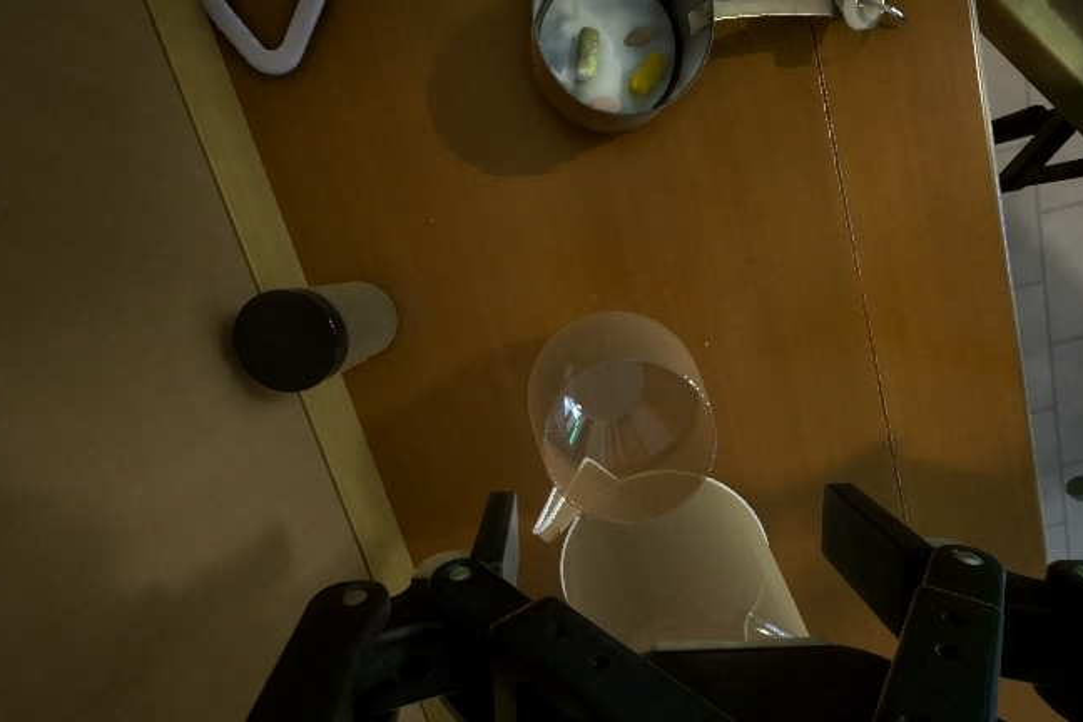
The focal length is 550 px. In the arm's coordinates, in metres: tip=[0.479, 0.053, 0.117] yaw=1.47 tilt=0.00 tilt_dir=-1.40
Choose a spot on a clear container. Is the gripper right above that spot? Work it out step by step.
Clear container: pixel (617, 406)
Going straight down, the gripper lands at: (617, 384)
Gap right in the picture ≈ -0.001 m
Gap up in the picture ≈ -0.013 m
Picture right, in the arm's axes = (cos(yaw), sin(yaw)) = (cos(1.47), sin(1.47)) = (0.101, 0.995)
Picture up, in the arm's axes = (-sin(yaw), cos(yaw)) = (-0.995, 0.101)
Move = gap right * picture right + gap up * picture up = -0.001 * (0.101, 0.995) + (-0.013) * (-0.995, 0.101) = (0.013, -0.002) m
Goal = tip + move = (0.479, 0.053) + (0.013, -0.002) = (0.492, 0.051) m
Length of the move = sqrt(0.013^2 + (-0.002)^2) = 0.013 m
Lined up (within 0.02 m)? 0.013 < 0.02, so yes
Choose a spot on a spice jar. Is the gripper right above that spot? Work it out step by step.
Spice jar: pixel (381, 323)
Going straight down, the gripper lands at: (617, 384)
Gap right in the picture ≈ -0.125 m
Gap up in the picture ≈ 0.042 m
Picture right, in the arm's axes = (cos(yaw), sin(yaw)) = (cos(1.47), sin(1.47)) = (0.101, 0.995)
Picture up, in the arm's axes = (-sin(yaw), cos(yaw)) = (-0.995, 0.101)
Move = gap right * picture right + gap up * picture up = -0.125 * (0.101, 0.995) + 0.042 * (-0.995, 0.101) = (-0.054, -0.120) m
Goal = tip + move = (0.479, 0.053) + (-0.054, -0.120) = (0.425, -0.067) m
Length of the move = sqrt((-0.054)^2 + (-0.120)^2) = 0.132 m
Lined up (within 0.02 m)? 0.132 >= 0.02, so no
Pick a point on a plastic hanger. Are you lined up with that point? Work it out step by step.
Plastic hanger: pixel (306, 17)
Going straight down, the gripper lands at: (617, 384)
Gap right in the picture ≈ -0.157 m
Gap up in the picture ≈ 0.196 m
Picture right, in the arm's axes = (cos(yaw), sin(yaw)) = (cos(1.47), sin(1.47)) = (0.101, 0.995)
Picture up, in the arm's axes = (-sin(yaw), cos(yaw)) = (-0.995, 0.101)
Move = gap right * picture right + gap up * picture up = -0.157 * (0.101, 0.995) + 0.196 * (-0.995, 0.101) = (-0.211, -0.136) m
Goal = tip + move = (0.479, 0.053) + (-0.211, -0.136) = (0.268, -0.083) m
Length of the move = sqrt((-0.211)^2 + (-0.136)^2) = 0.251 m
Lined up (within 0.02 m)? 0.251 >= 0.02, so no
